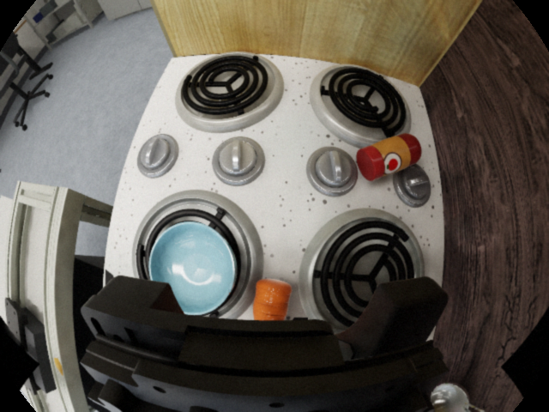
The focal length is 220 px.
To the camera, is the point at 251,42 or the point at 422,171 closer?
the point at 422,171

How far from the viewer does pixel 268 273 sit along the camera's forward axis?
19.4 centimetres

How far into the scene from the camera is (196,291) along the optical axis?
0.17m

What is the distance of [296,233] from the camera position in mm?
202

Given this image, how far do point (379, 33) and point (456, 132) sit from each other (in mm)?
154

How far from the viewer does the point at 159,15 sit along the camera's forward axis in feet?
0.59

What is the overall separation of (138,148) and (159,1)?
0.648 ft

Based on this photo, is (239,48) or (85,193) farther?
(85,193)

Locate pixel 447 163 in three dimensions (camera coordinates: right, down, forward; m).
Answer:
(0.212, -0.052, 0.204)

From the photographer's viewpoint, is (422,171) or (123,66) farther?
(123,66)

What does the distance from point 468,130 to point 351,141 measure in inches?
5.68

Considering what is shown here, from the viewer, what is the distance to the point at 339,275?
0.581ft

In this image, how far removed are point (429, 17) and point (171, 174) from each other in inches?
13.94

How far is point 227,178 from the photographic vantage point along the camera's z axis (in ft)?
0.68

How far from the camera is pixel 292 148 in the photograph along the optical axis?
0.728 ft

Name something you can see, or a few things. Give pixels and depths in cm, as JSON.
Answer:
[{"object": "sauce bottle", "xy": [394, 150], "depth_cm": 18.3}, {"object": "dial", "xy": [158, 153], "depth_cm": 20.7}, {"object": "light blue bowl", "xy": [195, 263], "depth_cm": 17.4}]

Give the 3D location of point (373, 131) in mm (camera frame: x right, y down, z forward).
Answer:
(115, -86, 224)

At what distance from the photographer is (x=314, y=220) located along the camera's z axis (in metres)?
0.20
